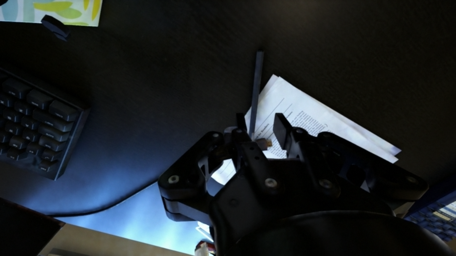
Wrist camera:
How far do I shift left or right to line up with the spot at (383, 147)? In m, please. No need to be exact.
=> 0.24 meters right
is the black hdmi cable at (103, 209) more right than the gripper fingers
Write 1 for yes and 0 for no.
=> 0
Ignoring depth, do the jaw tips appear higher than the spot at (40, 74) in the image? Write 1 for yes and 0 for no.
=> 0
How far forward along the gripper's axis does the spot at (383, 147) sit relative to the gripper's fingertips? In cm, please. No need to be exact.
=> 7 centimeters
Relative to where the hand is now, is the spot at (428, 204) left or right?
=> right
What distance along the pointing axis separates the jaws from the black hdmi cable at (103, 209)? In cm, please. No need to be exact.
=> 8 centimeters
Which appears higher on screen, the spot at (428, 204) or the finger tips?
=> the finger tips
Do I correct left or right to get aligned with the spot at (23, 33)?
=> left
